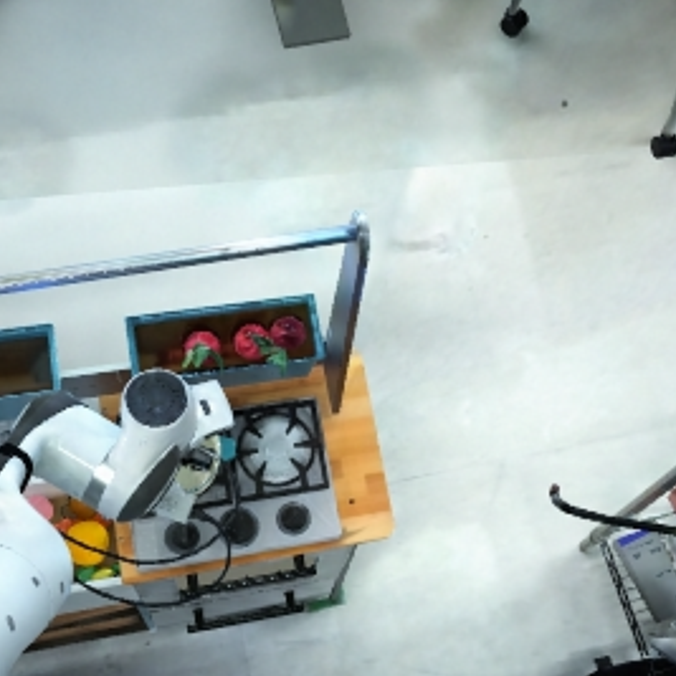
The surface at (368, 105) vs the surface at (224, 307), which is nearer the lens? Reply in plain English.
It looks like the surface at (224, 307) is nearer.
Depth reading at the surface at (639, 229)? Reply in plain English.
It's roughly 8.6 feet from the lens.
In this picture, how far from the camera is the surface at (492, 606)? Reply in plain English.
Somewhere near 7.5 feet.
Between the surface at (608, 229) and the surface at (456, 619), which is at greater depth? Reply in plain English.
The more distant is the surface at (608, 229).
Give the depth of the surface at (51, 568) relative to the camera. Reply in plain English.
3.8 feet, roughly.
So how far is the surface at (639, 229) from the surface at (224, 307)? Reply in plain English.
Estimated: 4.2 feet.
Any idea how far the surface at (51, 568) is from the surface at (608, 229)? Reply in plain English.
5.7 feet
